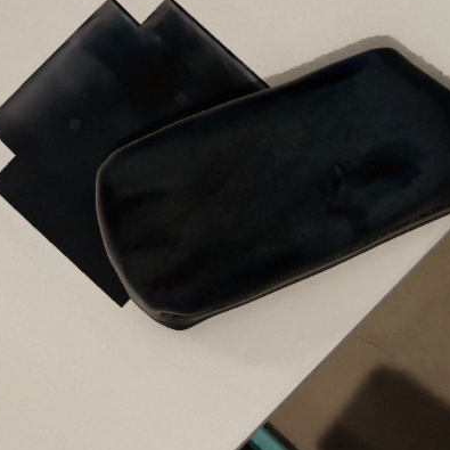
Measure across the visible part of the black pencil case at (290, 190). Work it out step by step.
Physical span ≈ 10.1 cm
Opposite edges: (249, 94), (324, 270)
Span in the image = √((324 - 249)² + (270 - 94)²) = 191 px
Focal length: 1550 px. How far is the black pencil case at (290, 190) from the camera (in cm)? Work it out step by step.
Distance = focal length × physical span / span in the image = 1550 × 10.1 / 191 = 82.0 cm
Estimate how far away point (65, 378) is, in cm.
83.7
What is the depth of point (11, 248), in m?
0.848
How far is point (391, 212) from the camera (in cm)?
79.8
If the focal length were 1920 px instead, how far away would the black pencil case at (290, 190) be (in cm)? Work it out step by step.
Distance = focal length × physical span / span in the image = 1920 × 10.1 / 191 = 101.5 cm
